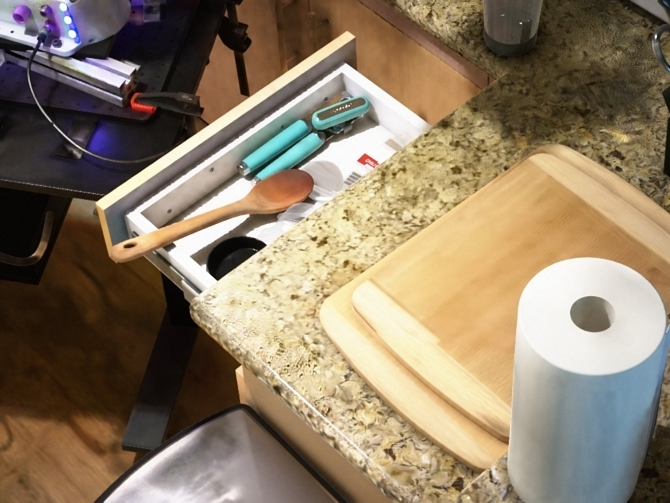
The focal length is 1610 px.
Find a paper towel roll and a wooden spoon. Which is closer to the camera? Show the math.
Paper towel roll: at (580, 381), depth ≈ 145.9 cm
Wooden spoon: at (286, 186), depth ≈ 227.3 cm
Comparison: 145.9 < 227.3
Closer to the camera: paper towel roll
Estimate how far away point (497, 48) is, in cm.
224.4
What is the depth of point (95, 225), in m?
3.199
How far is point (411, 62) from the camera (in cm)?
247.3
